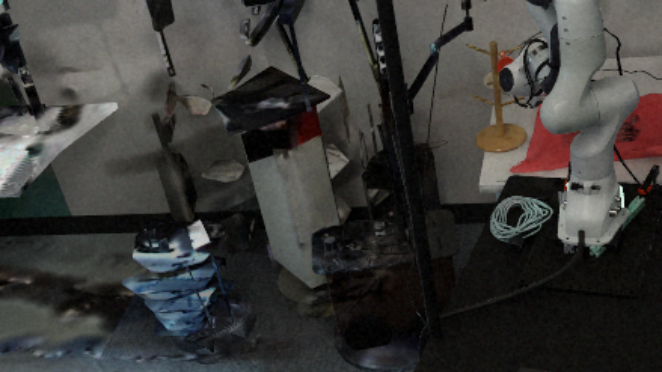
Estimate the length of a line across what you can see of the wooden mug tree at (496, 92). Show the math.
Actual size ≈ 36.1 cm
Endpoints: (492, 40), (502, 152)
Apparent size = √((502 − 492)² + (152 − 40)²) = 112 px
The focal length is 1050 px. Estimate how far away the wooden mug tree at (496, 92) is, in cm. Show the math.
Distance = focal length × actual size ÷ apparent size = 1050 × 36.1 ÷ 112 = 338.4 cm
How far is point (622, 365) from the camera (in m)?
2.45
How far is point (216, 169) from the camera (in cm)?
416.8
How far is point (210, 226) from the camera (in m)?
3.76
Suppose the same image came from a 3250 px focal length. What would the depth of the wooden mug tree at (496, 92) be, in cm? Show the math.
Distance = focal length × actual size ÷ apparent size = 3250 × 36.1 ÷ 112 = 1047.5 cm
